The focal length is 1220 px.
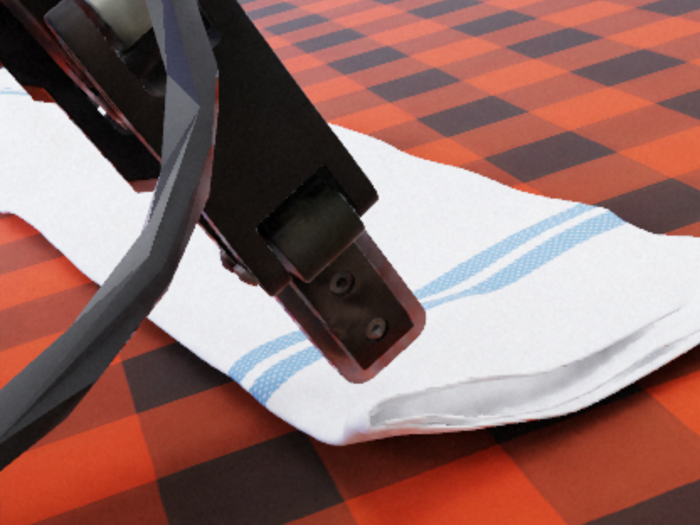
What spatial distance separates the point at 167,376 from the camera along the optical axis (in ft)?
1.243

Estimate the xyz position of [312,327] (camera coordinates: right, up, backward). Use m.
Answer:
(-0.007, -0.012, -0.235)

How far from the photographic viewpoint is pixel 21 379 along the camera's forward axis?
10.1cm

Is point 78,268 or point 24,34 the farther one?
point 78,268

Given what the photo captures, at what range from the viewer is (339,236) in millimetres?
200

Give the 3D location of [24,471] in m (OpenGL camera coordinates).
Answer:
(-0.090, -0.058, -0.343)

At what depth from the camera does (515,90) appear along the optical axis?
581 mm

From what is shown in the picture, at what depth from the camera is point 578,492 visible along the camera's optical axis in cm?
27.5

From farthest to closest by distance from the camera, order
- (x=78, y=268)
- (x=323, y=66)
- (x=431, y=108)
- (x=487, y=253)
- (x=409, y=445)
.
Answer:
(x=323, y=66)
(x=431, y=108)
(x=78, y=268)
(x=487, y=253)
(x=409, y=445)

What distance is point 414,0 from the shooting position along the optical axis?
2.744ft

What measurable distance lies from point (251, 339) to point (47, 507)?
7.8 centimetres

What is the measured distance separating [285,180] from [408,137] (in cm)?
36.3

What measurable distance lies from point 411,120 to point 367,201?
0.379 meters

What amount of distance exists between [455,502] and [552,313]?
0.080 metres

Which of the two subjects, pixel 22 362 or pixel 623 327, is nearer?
pixel 623 327

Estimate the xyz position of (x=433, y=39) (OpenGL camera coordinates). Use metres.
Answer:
(0.049, 0.131, -0.717)

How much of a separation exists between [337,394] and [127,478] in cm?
6.0

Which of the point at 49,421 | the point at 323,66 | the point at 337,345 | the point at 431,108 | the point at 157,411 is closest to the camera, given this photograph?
the point at 49,421

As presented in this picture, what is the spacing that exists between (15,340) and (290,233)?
26.1cm

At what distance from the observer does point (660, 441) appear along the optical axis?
0.286 metres

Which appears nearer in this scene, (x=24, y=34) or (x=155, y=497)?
(x=24, y=34)

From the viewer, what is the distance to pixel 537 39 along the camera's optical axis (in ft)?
2.170

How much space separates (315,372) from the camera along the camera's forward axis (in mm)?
336
